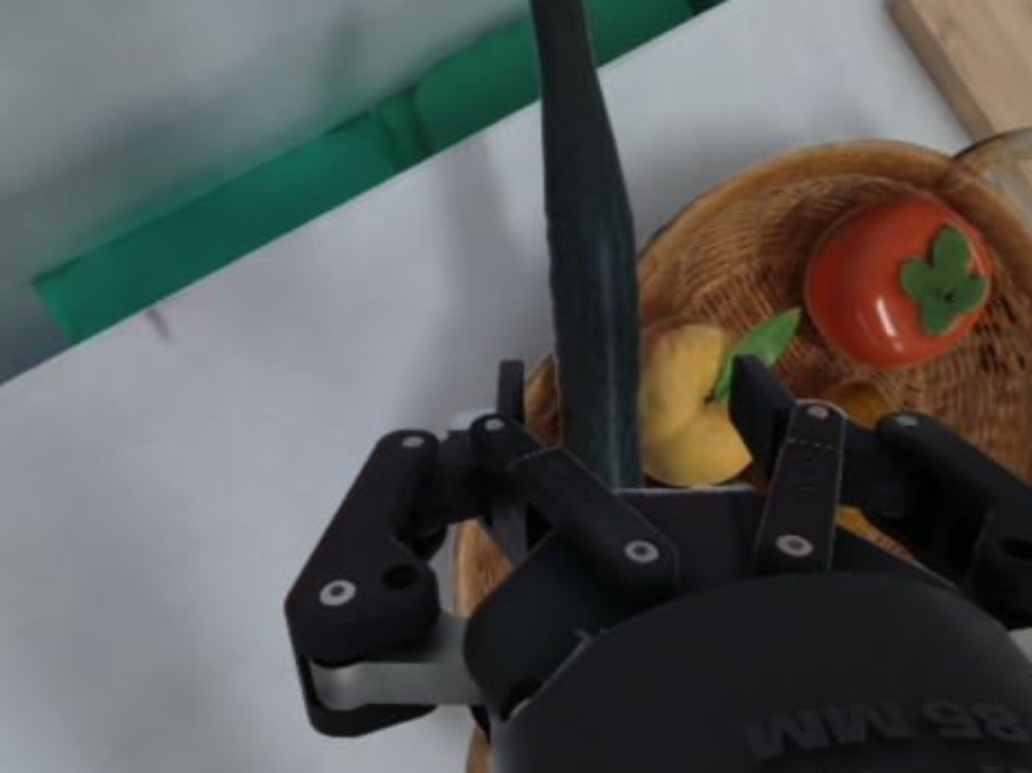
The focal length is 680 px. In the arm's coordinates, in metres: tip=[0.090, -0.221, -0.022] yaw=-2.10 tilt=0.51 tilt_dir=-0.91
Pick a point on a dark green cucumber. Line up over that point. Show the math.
Dark green cucumber: at (558, 19)
Where the gripper would land: (576, 385)
Offset right in the picture ~ -0.009 m
Offset up in the picture ~ 0.129 m
Picture right, in the arm's axes = (cos(yaw), sin(yaw)) = (cos(-2.10), sin(-2.10)) = (-0.505, -0.863)
Picture up, in the arm's axes = (-sin(yaw), cos(yaw)) = (0.863, -0.505)
Move = offset right * picture right + offset up * picture up = -0.009 * (-0.505, -0.863) + 0.129 * (0.863, -0.505) = (0.116, -0.057) m
Goal = tip + move = (0.090, -0.221) + (0.116, -0.057) = (0.206, -0.278) m
Length of the move = sqrt(0.116**2 + (-0.057)**2) = 0.129 m
Lined up before the move (within 0.02 m)? 0.129 >= 0.02, so no
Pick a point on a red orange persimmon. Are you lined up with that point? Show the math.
Red orange persimmon: at (869, 301)
Where the gripper would land: (576, 385)
Offset right in the picture ~ 0.158 m
Offset up in the picture ~ 0.035 m
Picture right, in the arm's axes = (cos(yaw), sin(yaw)) = (cos(-2.10), sin(-2.10)) = (-0.505, -0.863)
Picture up, in the arm's axes = (-sin(yaw), cos(yaw)) = (0.863, -0.505)
Move = offset right * picture right + offset up * picture up = 0.158 * (-0.505, -0.863) + 0.035 * (0.863, -0.505) = (-0.050, -0.154) m
Goal = tip + move = (0.090, -0.221) + (-0.050, -0.154) = (0.040, -0.375) m
Length of the move = sqrt((-0.050)**2 + (-0.154)**2) = 0.162 m
Lined up (within 0.02 m)? 0.162 >= 0.02, so no
